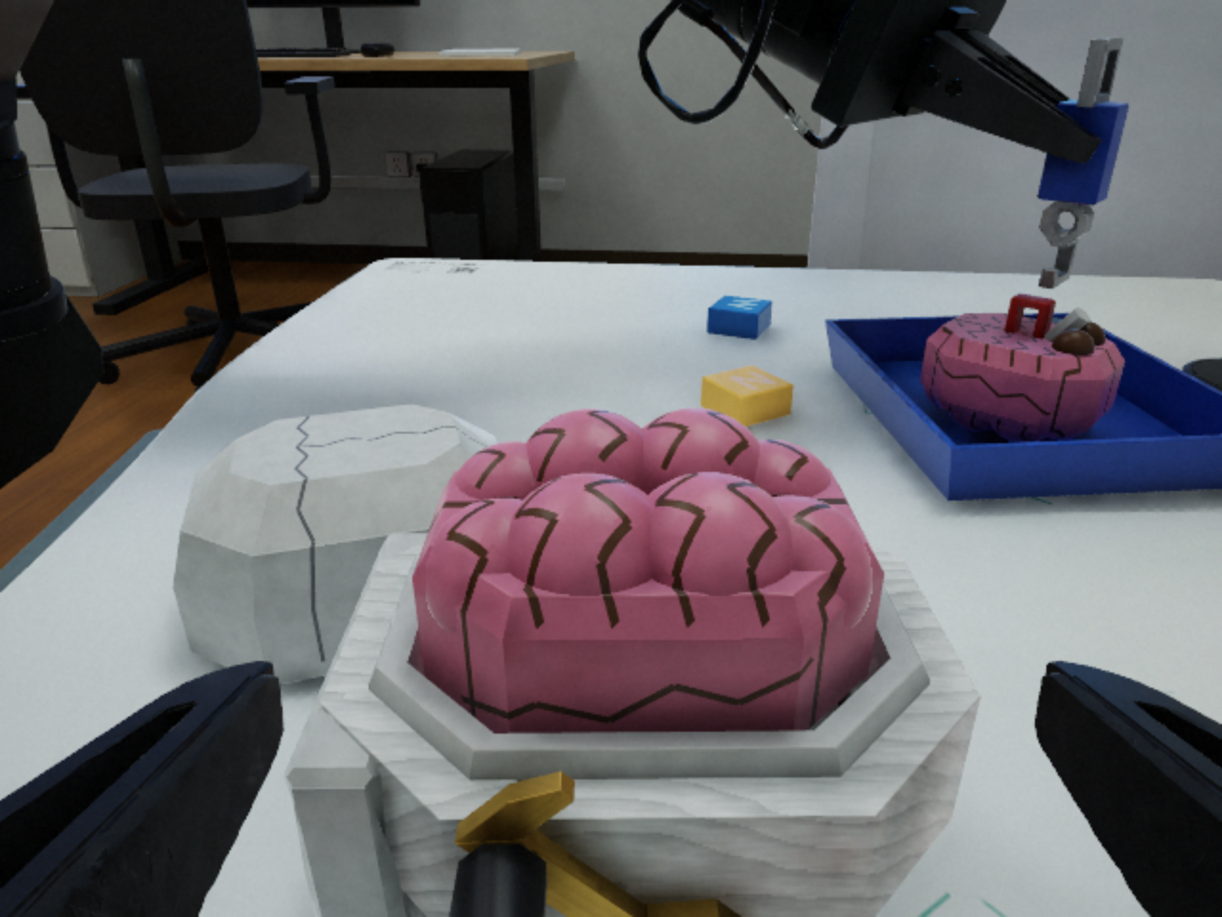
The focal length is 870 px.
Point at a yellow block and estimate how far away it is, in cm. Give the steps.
Pixel: (749, 384)
Opposite edges: (701, 395), (792, 395)
Size in pixels = 792 - 701 = 91 px
Actual size: about 4.1 cm
Depth = focal length * actual size / size in pixels = 870 * 4.1 / 91 = 39.2 cm
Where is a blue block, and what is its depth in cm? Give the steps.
Pixel: (751, 318)
Opposite edges: (708, 313), (771, 321)
Size in pixels = sqrt((771 - 708)^2 + (321 - 313)^2) = 64 px
Actual size: about 3.7 cm
Depth = focal length * actual size / size in pixels = 870 * 3.7 / 64 = 50.3 cm
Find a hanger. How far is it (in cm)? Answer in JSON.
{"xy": [1089, 182], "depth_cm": 33.2}
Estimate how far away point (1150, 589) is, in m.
0.269
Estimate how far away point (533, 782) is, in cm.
10.6
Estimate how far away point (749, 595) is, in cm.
11.5
